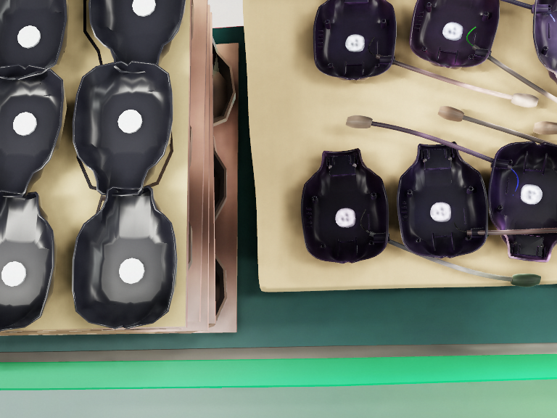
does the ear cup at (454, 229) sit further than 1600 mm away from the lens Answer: No.
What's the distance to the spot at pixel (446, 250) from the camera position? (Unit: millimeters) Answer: 801 mm.
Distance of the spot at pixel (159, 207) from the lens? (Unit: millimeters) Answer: 668 mm.
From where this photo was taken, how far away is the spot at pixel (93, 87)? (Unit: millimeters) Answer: 707 mm.
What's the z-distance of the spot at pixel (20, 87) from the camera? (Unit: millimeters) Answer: 725 mm.
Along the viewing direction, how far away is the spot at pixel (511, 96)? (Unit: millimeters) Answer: 818 mm.
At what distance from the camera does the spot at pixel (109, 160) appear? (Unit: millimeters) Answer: 698 mm.
